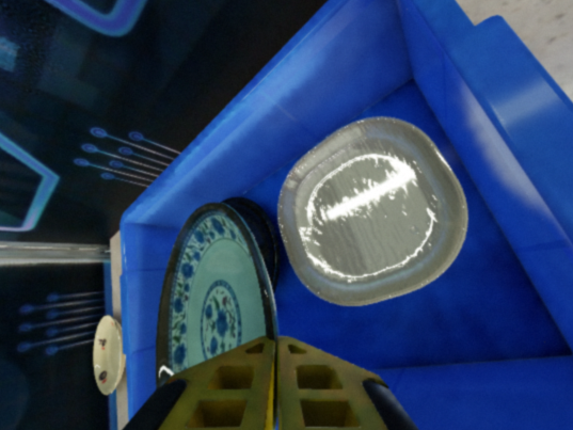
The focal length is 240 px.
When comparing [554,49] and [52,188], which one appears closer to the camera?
[554,49]

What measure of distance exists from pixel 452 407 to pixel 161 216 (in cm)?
32.9

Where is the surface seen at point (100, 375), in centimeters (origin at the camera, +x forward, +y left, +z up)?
(48.7, 40.0, -34.7)

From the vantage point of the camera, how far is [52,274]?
1.747ft

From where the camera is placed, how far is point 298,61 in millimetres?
168

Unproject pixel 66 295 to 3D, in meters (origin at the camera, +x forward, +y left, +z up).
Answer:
(0.534, 0.509, -0.188)

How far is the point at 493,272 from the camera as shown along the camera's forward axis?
0.155 metres

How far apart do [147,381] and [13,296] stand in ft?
1.541

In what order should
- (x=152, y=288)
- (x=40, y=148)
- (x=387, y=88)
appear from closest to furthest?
1. (x=387, y=88)
2. (x=152, y=288)
3. (x=40, y=148)

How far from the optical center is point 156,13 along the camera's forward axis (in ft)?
0.765

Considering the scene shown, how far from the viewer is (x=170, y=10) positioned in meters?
0.234

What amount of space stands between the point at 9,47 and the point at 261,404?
361 millimetres

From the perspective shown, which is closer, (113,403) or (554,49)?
(554,49)

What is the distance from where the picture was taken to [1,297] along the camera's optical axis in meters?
0.459

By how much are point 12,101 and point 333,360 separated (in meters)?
0.404

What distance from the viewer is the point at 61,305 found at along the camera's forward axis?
0.519 metres

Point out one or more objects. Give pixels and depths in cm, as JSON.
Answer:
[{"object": "cream plate", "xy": [107, 378], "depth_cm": 47.9}, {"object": "clear plate", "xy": [368, 205], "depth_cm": 20.3}]

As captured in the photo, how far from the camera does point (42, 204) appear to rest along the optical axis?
1.358 ft
